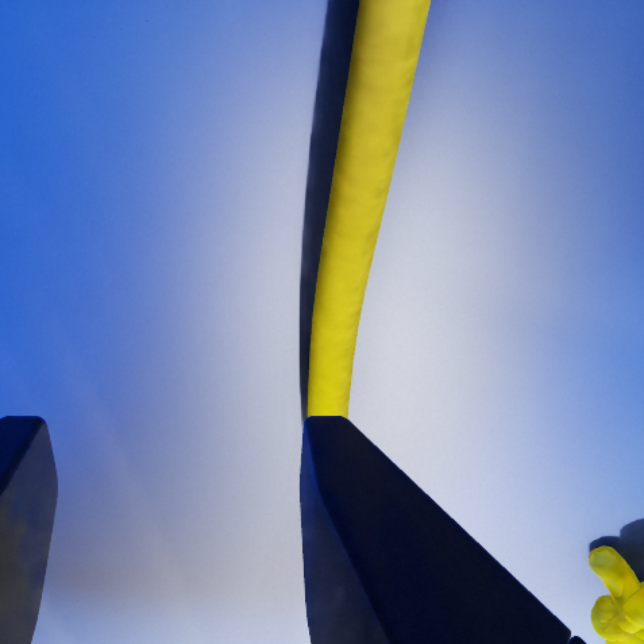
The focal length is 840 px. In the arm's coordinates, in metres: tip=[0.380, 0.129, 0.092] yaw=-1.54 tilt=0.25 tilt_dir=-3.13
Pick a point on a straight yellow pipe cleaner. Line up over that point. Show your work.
Straight yellow pipe cleaner: at (386, 35)
Going straight down, the gripper lands at: (194, 101)
Offset right in the image ≈ 0.023 m
Offset up in the image ≈ 0.017 m
Image right, in the arm's axes = (cos(yaw), sin(yaw)) = (cos(-1.54), sin(-1.54)) = (0.031, -1.000)
Image up, in the arm's axes = (-sin(yaw), cos(yaw)) = (1.000, 0.031)
Move = offset right * image right + offset up * image up = 0.023 * (0.031, -1.000) + 0.017 * (1.000, 0.031) = (0.018, -0.022) m
New position = tip + move = (0.380, 0.129) + (0.018, -0.022) = (0.398, 0.107) m
Distance to move = sqrt(0.018^2 + (-0.022)^2) = 0.028 m
Lined up already (within 0.02 m)? 0.028 >= 0.02, so no
